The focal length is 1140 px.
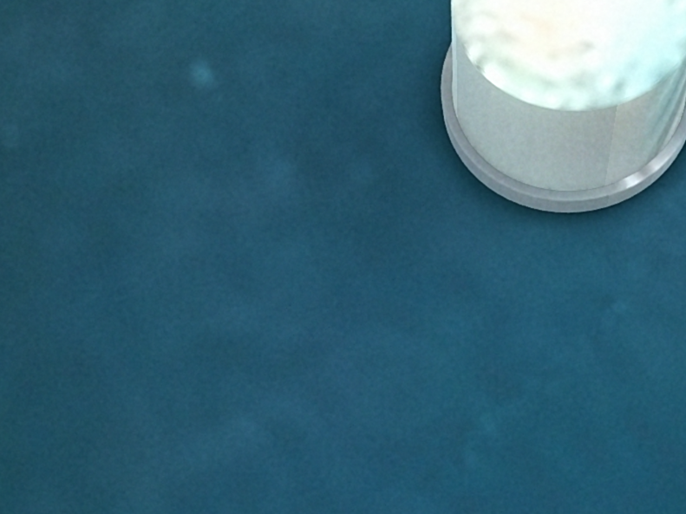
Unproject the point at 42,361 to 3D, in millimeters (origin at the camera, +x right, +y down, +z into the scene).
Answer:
(-68, 24, 258)

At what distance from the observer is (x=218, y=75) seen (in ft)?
0.901

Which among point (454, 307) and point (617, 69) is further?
point (454, 307)

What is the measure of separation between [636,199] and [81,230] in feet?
0.417

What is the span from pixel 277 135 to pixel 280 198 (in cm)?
1.6

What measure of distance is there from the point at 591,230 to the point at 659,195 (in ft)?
0.055

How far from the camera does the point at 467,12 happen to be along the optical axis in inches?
8.62

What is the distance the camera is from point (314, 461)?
242 millimetres

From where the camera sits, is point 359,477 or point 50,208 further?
point 50,208

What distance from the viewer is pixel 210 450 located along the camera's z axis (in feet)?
0.808

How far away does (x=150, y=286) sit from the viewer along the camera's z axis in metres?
0.260

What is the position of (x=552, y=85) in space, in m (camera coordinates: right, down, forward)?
(0.039, -0.032, 0.212)

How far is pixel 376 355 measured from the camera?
247mm

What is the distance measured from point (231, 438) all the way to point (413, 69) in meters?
0.095

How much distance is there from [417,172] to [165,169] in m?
0.060

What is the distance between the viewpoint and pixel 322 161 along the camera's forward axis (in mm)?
264

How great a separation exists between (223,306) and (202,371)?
15 mm

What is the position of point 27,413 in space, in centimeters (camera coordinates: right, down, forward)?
(-7.1, 3.5, 25.5)

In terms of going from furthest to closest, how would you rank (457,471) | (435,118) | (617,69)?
(435,118)
(457,471)
(617,69)

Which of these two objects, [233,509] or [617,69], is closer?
[617,69]

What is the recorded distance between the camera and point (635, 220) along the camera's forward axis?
0.249m

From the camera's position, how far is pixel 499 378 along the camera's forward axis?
0.242 metres

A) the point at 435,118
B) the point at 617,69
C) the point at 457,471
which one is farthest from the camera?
the point at 435,118
